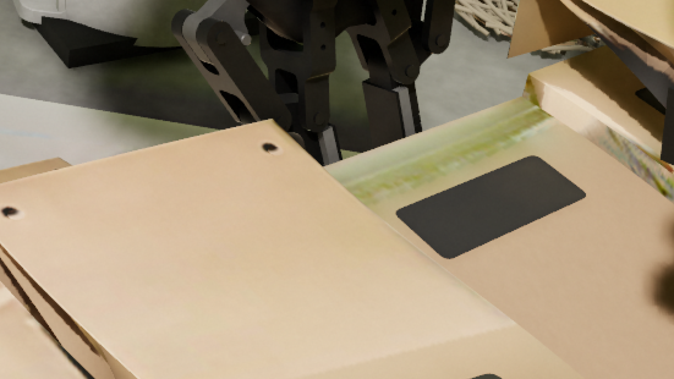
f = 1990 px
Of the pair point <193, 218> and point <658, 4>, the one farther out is point <658, 4>.
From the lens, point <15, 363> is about 61.1 cm away.
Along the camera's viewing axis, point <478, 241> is 75.5 cm out.
